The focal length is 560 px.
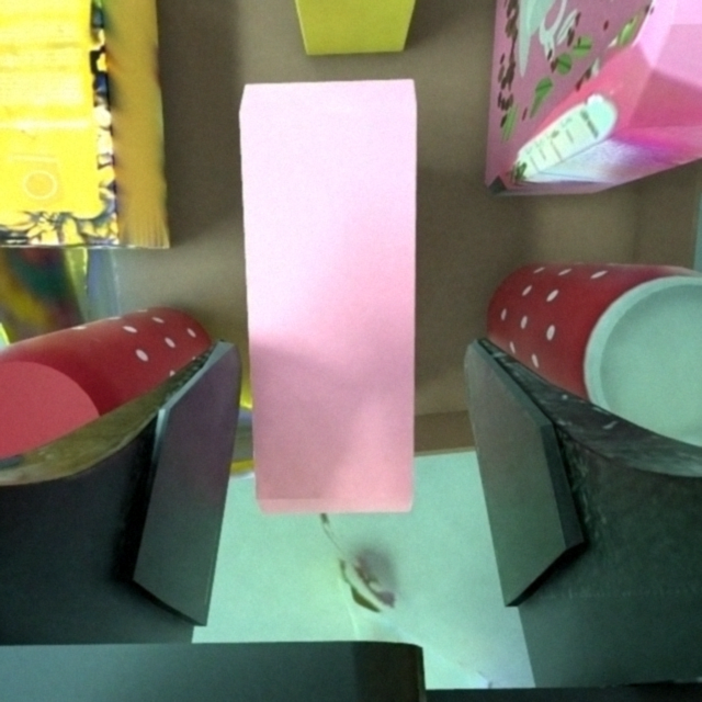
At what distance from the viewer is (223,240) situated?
0.951 feet

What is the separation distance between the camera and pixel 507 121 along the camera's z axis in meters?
0.244

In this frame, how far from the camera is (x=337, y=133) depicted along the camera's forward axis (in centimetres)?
14.2

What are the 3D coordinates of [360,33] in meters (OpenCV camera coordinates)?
(0.004, -0.141, 0.249)

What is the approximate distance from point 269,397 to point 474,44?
218mm

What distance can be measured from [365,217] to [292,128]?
0.029 meters

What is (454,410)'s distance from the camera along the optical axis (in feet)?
0.997

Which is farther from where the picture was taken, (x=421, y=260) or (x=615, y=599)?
(x=421, y=260)

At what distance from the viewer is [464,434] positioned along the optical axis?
0.929 feet

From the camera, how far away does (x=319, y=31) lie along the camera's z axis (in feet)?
0.805

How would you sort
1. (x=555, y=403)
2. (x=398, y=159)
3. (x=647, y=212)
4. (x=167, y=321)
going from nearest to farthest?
1. (x=555, y=403)
2. (x=398, y=159)
3. (x=167, y=321)
4. (x=647, y=212)

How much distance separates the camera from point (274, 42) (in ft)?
0.899

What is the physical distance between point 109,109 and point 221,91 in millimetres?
85

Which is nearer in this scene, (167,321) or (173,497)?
(173,497)

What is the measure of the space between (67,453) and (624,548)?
3.07 inches

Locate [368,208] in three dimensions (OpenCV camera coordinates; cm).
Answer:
(0.4, -3.7, 14.5)

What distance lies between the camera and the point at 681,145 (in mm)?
162
